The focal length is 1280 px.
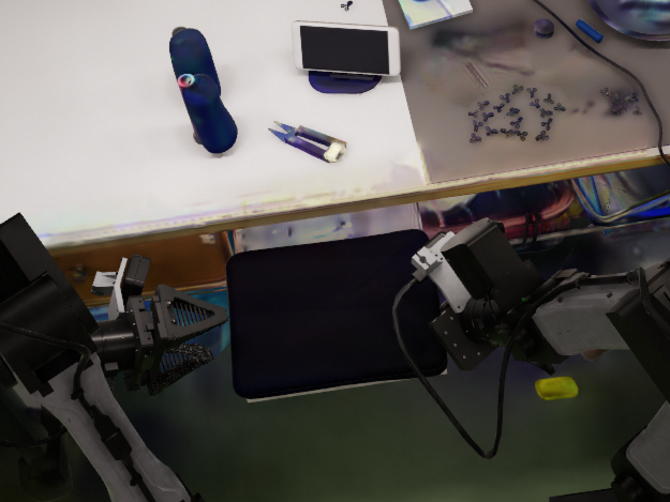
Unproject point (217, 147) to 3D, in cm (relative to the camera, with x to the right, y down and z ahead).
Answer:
(-13.2, -11.6, 142.8)

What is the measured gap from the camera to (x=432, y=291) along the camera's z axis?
4.597 feet

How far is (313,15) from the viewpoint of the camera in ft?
5.058

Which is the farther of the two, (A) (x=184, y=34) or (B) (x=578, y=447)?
(B) (x=578, y=447)

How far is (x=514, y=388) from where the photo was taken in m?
2.071

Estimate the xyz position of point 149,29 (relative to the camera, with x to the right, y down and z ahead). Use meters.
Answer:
(-0.226, -0.271, 1.559)

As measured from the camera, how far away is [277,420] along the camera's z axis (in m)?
2.087

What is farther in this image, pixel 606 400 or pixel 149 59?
pixel 606 400

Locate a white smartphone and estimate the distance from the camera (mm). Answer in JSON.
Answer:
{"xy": [353, 45], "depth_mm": 1450}

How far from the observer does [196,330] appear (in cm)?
133.0

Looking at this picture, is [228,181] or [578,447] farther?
[578,447]

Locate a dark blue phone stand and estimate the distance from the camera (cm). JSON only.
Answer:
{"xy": [337, 86], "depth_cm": 147.5}

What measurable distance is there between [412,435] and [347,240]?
681 mm

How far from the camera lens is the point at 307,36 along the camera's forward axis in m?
1.457

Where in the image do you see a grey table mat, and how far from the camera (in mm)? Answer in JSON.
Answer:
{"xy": [444, 134], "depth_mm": 1430}

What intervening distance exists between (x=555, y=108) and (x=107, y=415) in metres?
0.636

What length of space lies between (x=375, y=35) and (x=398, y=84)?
0.067 metres

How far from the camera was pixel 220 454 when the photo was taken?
81.38 inches

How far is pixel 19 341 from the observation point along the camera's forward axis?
102.7 centimetres

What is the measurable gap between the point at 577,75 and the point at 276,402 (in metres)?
0.875
